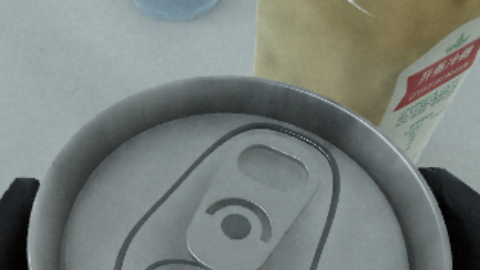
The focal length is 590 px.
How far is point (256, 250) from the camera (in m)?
0.07
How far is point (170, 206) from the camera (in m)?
0.08
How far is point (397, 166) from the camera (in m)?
0.08
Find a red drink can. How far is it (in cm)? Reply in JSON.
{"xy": [312, 267], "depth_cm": 7.5}
